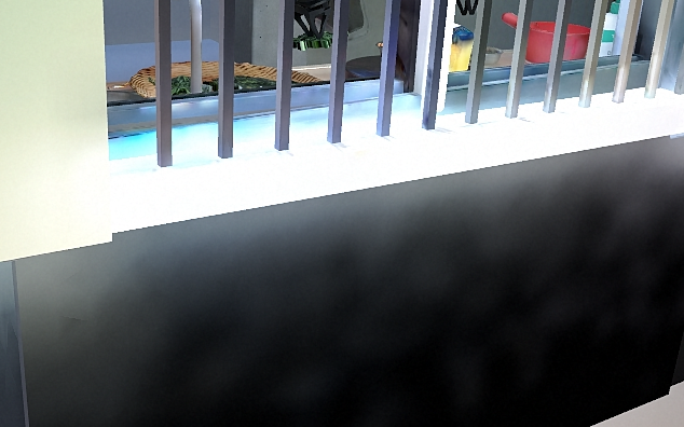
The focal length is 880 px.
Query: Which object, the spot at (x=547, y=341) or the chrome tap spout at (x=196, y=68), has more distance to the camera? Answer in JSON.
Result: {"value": "spot at (x=547, y=341)"}
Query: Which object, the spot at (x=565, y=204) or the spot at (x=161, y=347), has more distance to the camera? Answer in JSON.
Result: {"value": "spot at (x=565, y=204)"}
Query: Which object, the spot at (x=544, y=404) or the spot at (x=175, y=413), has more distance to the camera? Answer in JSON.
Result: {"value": "spot at (x=544, y=404)"}
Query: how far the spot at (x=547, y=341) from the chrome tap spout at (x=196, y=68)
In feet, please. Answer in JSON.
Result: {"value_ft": 4}
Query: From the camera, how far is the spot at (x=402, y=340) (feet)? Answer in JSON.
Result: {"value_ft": 6}
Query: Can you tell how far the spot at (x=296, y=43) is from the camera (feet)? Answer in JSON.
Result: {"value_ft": 7}
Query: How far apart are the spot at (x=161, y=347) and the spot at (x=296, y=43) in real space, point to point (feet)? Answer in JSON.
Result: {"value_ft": 3}
